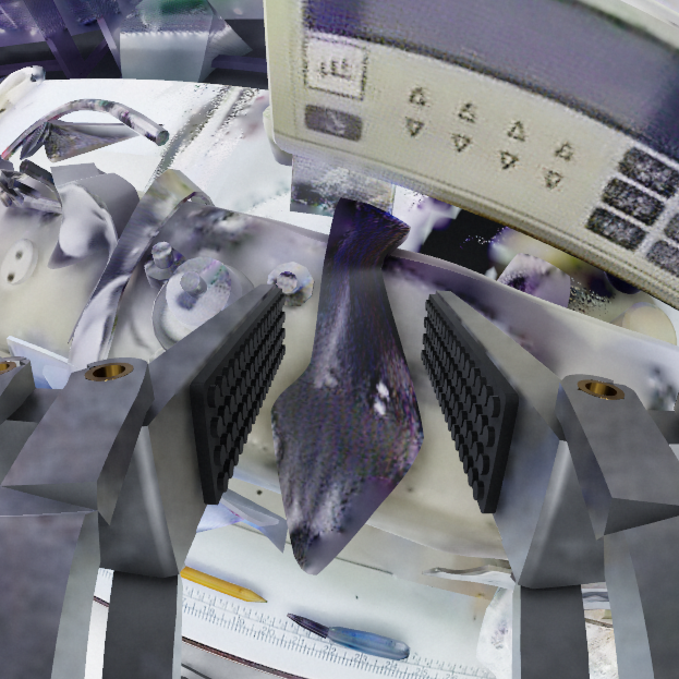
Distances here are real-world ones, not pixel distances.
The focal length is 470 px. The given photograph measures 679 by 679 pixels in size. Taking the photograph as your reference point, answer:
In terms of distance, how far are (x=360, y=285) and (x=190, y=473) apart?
9.6 cm

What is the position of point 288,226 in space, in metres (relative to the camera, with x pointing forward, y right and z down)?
(0.162, -0.018, -0.040)

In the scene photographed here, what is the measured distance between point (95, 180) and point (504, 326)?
0.145m

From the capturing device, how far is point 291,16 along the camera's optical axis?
111mm

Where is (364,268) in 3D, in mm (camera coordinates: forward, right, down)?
(148, 8, -22)

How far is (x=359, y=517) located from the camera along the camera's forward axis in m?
0.125

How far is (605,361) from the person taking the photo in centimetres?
14.2

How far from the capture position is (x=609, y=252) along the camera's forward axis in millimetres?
137

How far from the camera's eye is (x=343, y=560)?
33.6 cm

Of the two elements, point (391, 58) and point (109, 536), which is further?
point (391, 58)

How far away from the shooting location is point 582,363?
0.142 meters

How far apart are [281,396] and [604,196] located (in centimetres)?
11.4

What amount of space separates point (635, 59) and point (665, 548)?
0.377 ft

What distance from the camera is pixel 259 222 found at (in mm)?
159

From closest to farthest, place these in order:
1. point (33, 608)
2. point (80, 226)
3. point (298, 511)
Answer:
point (33, 608) < point (298, 511) < point (80, 226)

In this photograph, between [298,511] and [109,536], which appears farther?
[298,511]

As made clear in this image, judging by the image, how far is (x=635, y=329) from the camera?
1.120 ft

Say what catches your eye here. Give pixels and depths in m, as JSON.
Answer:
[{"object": "sewing machine", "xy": [479, 109], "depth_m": 0.118}, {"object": "cloth strip", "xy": [130, 244], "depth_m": 0.145}]
